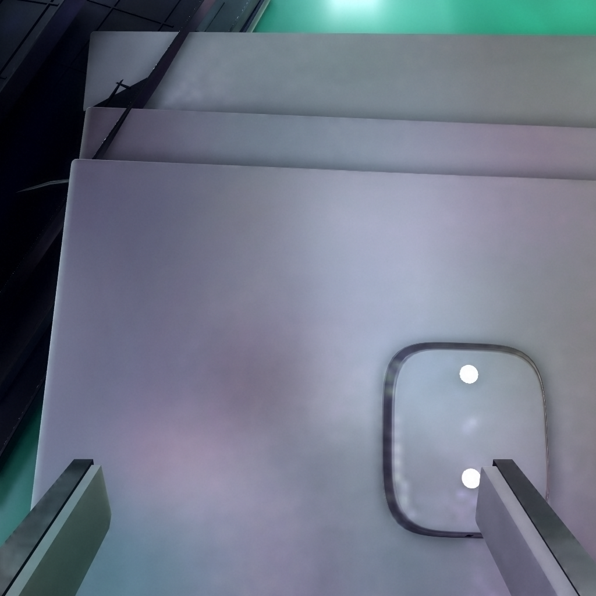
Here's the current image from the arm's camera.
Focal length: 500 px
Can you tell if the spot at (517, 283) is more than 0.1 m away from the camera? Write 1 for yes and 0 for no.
1

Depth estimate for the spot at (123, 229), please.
It's roughly 0.234 m from the lens.

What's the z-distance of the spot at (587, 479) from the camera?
It's 0.220 m away.

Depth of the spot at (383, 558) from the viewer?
0.212 m, roughly.

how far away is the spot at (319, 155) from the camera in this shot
That's 0.257 m.

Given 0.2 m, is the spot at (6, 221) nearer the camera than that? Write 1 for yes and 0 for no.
0

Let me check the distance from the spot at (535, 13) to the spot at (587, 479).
About 0.292 m, straight-line.

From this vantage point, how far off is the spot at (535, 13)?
Looks like 0.331 m.

